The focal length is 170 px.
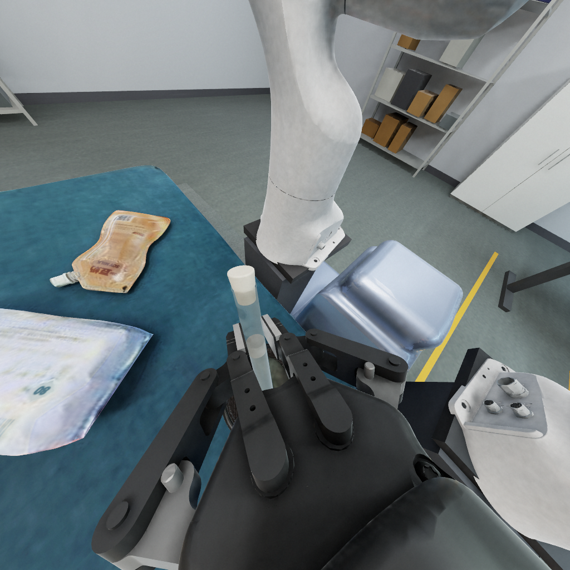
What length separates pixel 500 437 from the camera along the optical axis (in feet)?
0.70

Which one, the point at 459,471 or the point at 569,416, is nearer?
the point at 569,416

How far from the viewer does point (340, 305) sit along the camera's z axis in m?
0.40

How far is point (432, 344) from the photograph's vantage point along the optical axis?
31.5 centimetres

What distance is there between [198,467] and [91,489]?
0.24 meters

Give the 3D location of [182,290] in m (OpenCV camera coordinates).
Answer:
(-0.183, 0.010, 0.298)

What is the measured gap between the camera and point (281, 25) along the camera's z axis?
128mm

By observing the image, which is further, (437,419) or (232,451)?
(437,419)

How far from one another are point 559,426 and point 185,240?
1.990 ft

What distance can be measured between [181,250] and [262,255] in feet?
0.53

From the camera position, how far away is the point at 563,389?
9.16 inches

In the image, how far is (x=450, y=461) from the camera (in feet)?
0.80

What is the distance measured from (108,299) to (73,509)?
0.784 ft

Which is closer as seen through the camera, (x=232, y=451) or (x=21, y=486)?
(x=232, y=451)

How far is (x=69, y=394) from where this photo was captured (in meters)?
0.16

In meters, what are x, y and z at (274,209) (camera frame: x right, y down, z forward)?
(-0.017, -0.122, 0.268)

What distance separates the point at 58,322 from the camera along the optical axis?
0.665 feet

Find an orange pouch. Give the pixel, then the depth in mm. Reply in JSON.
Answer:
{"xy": [119, 271], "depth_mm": 276}
